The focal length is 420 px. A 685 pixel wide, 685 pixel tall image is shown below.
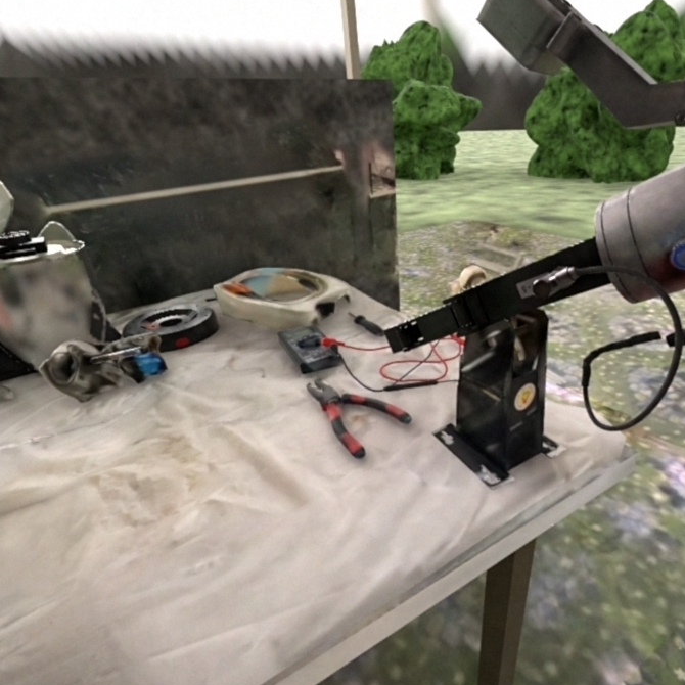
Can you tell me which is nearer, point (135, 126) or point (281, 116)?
point (135, 126)

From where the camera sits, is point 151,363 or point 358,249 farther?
point 358,249

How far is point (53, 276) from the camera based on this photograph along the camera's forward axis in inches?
27.51

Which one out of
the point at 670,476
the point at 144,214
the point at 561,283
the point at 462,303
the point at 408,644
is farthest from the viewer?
the point at 670,476

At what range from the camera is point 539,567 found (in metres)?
1.007

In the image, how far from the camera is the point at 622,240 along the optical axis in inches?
7.05

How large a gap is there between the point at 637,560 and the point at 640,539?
7.5 cm

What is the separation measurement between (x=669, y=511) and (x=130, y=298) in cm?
158.4

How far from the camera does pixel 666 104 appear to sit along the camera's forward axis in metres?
0.162

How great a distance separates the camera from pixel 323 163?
1.169 metres

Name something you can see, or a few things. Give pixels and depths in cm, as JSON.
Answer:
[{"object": "cream ring-shaped housing", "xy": [246, 305], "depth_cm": 80.6}, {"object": "black metal bracket", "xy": [518, 369], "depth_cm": 44.5}, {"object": "black multimeter", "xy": [299, 340], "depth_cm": 70.2}, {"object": "motor", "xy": [82, 367], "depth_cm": 65.6}, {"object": "silver kettle", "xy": [24, 272], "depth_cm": 67.6}, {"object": "red handled pliers", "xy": [325, 392], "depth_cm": 59.3}]

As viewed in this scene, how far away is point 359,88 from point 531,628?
4.543 feet

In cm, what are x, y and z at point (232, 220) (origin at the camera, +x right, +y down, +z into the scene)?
(-26.2, -31.3, 115.8)

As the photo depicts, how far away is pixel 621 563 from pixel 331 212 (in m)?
1.224

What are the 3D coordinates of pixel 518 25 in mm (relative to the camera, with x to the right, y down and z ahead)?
(85, -149, 192)

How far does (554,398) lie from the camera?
162.4 cm

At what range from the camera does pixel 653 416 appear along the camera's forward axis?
1.436 meters

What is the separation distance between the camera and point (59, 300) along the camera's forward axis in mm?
712
